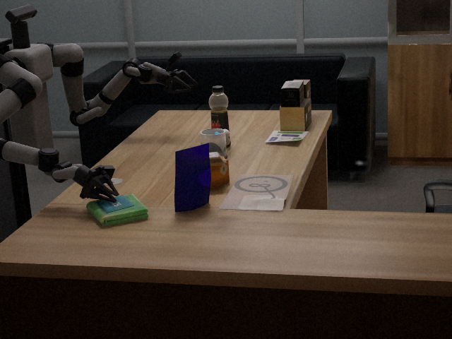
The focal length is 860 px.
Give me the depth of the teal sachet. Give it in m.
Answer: The depth is 2.55m.
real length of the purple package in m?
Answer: 0.20m end to end.
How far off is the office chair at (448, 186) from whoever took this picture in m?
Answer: Around 3.08m.
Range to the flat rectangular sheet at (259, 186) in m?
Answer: Maybe 2.74m.
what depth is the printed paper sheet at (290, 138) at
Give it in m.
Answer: 3.24m from the camera.
